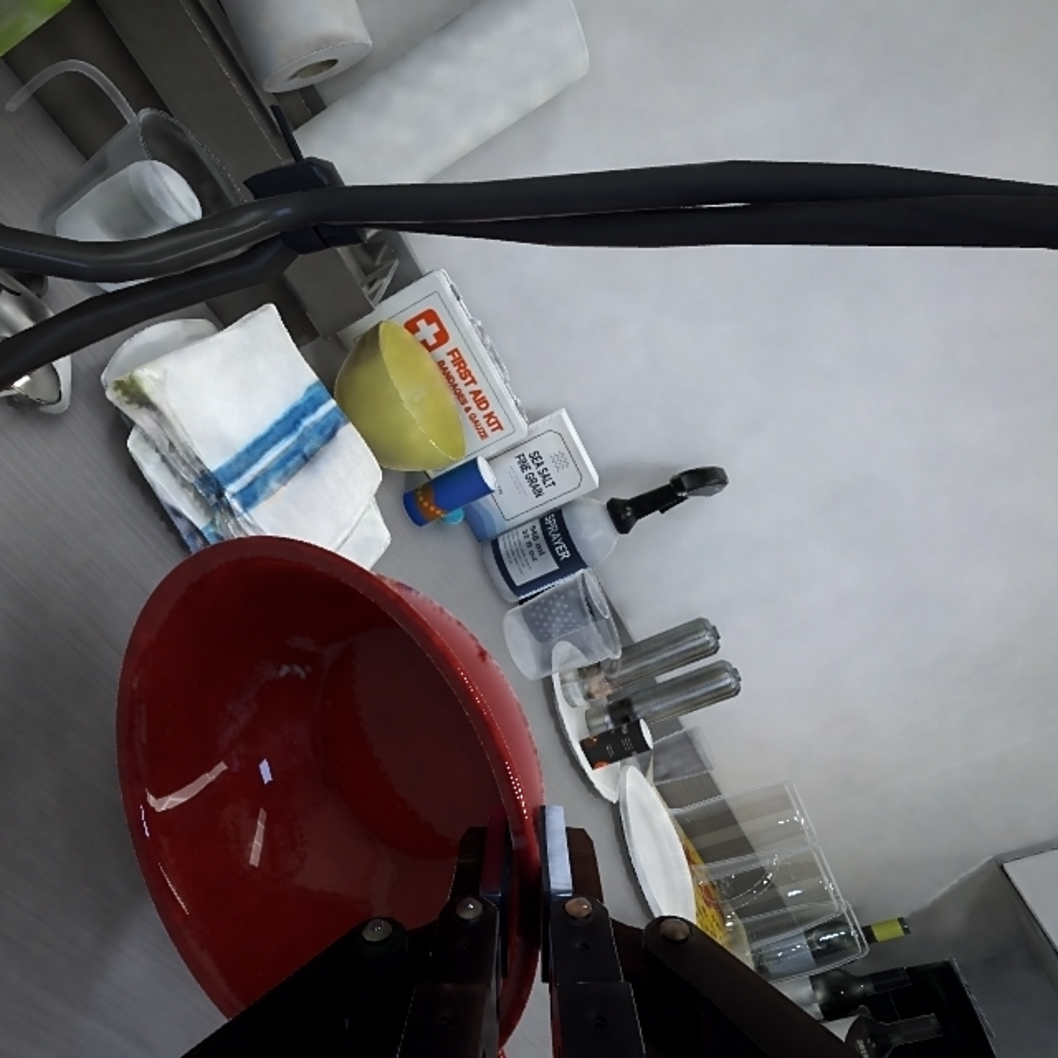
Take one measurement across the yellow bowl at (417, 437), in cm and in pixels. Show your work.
Real span: about 13.9 cm
Opposite edges: (357, 340), (444, 467)
Apparent span = sqrt((444 - 357)^2 + (467 - 340)^2) = 154 px
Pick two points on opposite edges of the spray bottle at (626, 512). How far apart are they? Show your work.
Real span: about 31.5 cm
Opposite edges: (489, 576), (723, 468)
Apparent span = sqrt((723 - 489)^2 + (576 - 468)^2) = 258 px
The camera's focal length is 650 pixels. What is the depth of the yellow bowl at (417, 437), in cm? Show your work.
Distance from the camera = focal length * real span / apparent span = 650 * 13.9 / 154 = 58.7 cm
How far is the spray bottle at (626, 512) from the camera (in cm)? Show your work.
Distance from the camera = focal length * real span / apparent span = 650 * 31.5 / 258 = 79.4 cm
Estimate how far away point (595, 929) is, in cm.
12.9
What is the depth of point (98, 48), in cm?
40.4
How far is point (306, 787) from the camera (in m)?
0.26
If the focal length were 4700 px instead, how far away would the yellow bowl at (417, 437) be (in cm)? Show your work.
Distance from the camera = focal length * real span / apparent span = 4700 * 13.9 / 154 = 424.2 cm
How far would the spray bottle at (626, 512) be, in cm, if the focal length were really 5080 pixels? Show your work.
Distance from the camera = focal length * real span / apparent span = 5080 * 31.5 / 258 = 620.2 cm
